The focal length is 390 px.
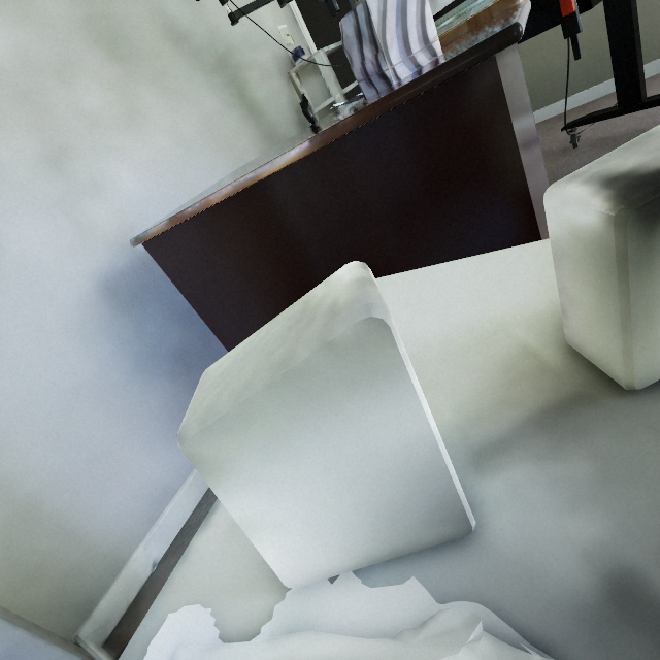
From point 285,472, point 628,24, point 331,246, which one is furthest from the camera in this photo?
point 628,24

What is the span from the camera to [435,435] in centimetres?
11.3

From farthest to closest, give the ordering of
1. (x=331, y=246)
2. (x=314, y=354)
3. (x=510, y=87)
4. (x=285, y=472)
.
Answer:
(x=331, y=246) → (x=510, y=87) → (x=285, y=472) → (x=314, y=354)

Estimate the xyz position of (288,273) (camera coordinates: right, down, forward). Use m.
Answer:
(-0.093, -0.125, 0.861)

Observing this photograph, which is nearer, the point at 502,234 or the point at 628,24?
the point at 502,234

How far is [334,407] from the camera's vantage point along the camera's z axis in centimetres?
10.6

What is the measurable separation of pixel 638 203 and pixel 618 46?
2.305 m

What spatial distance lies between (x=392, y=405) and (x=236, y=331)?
1.005m

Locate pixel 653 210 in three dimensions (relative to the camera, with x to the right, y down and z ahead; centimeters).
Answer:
(9.6, -3.5, 11.4)

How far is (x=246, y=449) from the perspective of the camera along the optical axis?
0.371 ft

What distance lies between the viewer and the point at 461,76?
0.516 metres

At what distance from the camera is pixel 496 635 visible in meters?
0.112

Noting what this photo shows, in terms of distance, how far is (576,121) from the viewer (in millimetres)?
2005

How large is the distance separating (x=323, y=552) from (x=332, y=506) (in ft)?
0.087

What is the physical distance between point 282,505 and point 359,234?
0.651 metres

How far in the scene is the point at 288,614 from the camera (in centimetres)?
14.7

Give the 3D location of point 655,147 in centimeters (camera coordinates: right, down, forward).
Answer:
(11.0, -6.2, 13.1)

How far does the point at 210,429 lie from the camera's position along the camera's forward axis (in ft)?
0.357

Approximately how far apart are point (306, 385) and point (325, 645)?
0.293 feet

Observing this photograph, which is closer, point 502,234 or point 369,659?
point 369,659

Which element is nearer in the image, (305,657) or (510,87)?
(305,657)

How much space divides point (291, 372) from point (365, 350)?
0.79 inches

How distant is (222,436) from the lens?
110 millimetres
